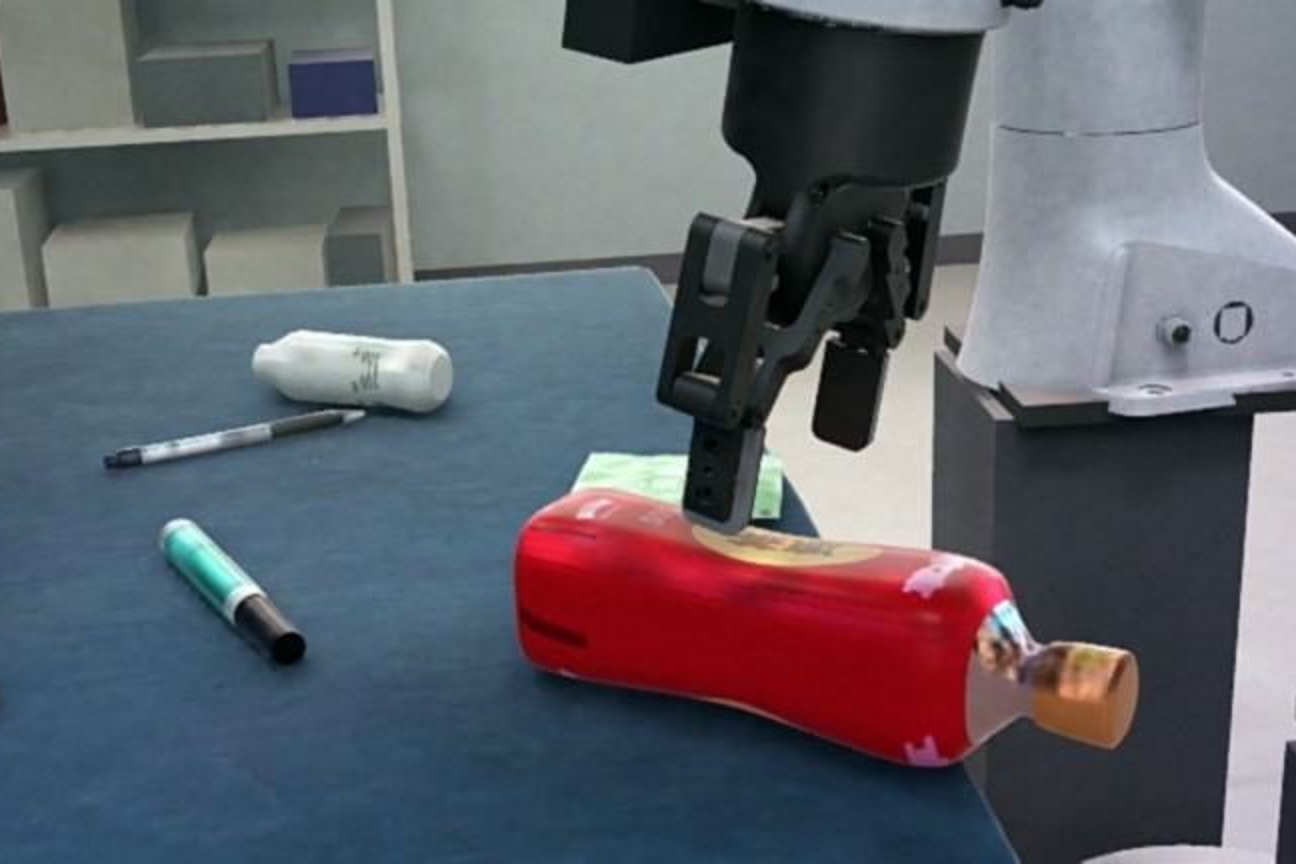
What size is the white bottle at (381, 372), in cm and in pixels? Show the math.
Physical size ≈ 11.4 cm
Endpoints: (262, 363), (451, 378)
Size in pixels = sqrt((451 - 262)^2 + (378 - 363)^2) = 190 px
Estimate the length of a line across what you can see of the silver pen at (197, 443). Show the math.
Physical size ≈ 14.3 cm
Endpoints: (104, 462), (363, 412)
Size in pixels = sqrt((363 - 104)^2 + (462 - 412)^2) = 264 px
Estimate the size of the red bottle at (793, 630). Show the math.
Physical size ≈ 18.8 cm
Endpoints: (514, 575), (1034, 679)
Size in pixels = sqrt((1034 - 514)^2 + (679 - 575)^2) = 530 px
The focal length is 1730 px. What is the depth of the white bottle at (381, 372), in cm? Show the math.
Depth = focal length * physical size / size in pixels = 1730 * 11.4 / 190 = 103.8 cm
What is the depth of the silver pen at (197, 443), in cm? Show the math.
Depth = focal length * physical size / size in pixels = 1730 * 14.3 / 264 = 93.7 cm
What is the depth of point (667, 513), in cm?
63.3
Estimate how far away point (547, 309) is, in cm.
119.4
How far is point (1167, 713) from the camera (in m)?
0.98
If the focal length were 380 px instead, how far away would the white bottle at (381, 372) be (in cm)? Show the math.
Depth = focal length * physical size / size in pixels = 380 * 11.4 / 190 = 22.8 cm
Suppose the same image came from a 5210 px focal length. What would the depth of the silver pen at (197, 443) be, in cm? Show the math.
Depth = focal length * physical size / size in pixels = 5210 * 14.3 / 264 = 282.2 cm
